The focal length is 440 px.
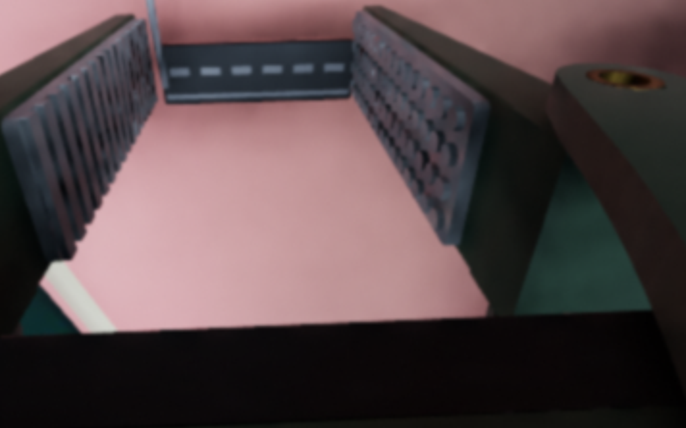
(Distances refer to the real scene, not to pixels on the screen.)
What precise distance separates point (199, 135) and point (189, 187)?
20 mm

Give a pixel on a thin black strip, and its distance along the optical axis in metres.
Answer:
[201, 70], 0.104 metres

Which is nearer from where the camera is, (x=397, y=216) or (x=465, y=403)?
(x=465, y=403)

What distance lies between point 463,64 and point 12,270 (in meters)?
0.065

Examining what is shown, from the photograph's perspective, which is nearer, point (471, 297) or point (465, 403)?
point (465, 403)

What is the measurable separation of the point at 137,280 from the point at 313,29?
114 millimetres

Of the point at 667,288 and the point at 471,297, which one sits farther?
the point at 471,297

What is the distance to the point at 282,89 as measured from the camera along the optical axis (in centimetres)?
11.2

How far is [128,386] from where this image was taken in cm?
2.0

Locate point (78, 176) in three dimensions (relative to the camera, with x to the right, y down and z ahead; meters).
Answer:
(-0.040, -0.006, 0.058)

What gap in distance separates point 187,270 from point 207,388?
0.155 meters

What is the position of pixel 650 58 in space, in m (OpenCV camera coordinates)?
(0.088, -0.049, 0.149)

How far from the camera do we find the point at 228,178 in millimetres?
144

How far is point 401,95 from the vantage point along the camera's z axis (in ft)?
0.250

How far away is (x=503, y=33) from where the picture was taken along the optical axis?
13.5 cm

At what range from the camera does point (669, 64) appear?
0.496 feet

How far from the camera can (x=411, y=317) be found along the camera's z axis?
0.198 m

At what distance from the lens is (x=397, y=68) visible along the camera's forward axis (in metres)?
0.077
